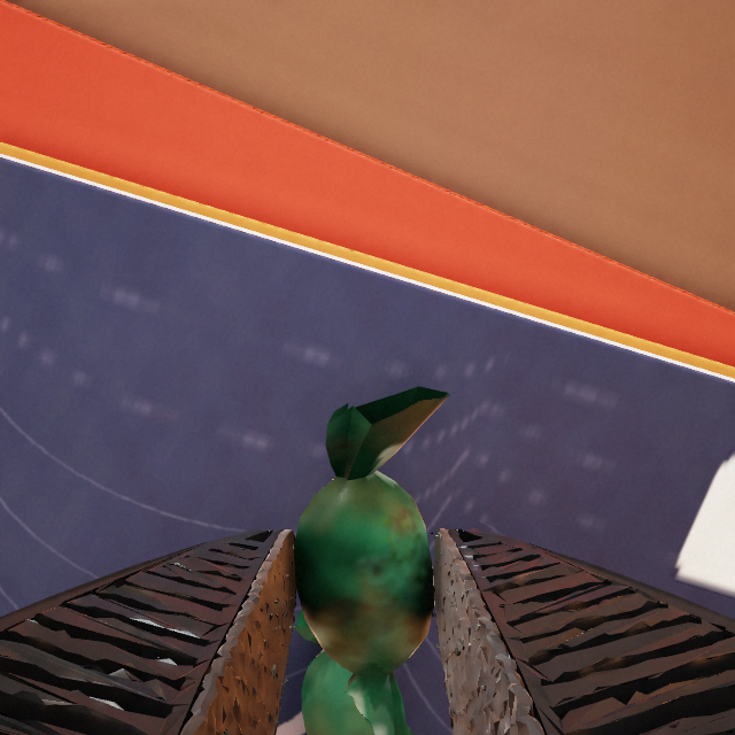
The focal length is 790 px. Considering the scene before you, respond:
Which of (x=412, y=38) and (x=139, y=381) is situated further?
(x=412, y=38)

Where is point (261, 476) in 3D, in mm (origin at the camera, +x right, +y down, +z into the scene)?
(-21, 21, 154)

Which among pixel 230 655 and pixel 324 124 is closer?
pixel 230 655

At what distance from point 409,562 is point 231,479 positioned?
0.067 metres

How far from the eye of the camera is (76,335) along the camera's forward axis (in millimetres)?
149

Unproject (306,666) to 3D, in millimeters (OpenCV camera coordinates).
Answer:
(-13, 62, 164)

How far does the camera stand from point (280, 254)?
0.468 feet

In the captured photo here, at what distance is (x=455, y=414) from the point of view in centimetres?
14.8

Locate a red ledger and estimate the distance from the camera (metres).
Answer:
(45, 77), 0.159 metres

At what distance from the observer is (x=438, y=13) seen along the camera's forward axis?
0.560 feet

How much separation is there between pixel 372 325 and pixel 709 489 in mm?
70

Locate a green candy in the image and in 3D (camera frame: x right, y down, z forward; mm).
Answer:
(348, 538), at (-2, 20, 94)

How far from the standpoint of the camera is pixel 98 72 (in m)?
0.158

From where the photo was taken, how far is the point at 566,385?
0.145 meters

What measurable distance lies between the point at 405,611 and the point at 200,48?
0.135m

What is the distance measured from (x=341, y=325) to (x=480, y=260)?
0.117ft

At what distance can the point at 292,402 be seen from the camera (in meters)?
0.150

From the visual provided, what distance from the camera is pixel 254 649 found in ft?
0.237
